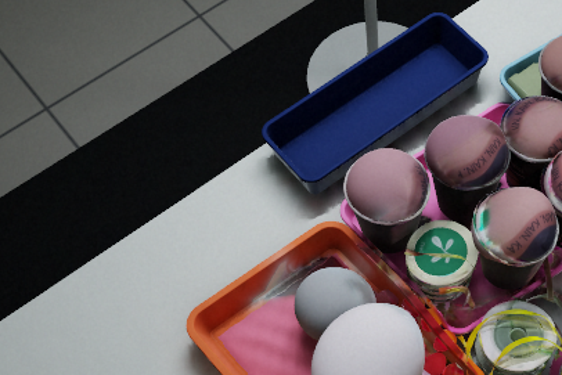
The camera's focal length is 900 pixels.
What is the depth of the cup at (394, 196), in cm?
83.3
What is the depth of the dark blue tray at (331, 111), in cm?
98.0
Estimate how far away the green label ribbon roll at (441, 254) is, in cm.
88.9
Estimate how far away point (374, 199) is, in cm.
80.6
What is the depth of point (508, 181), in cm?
92.5
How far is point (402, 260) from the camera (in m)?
0.894
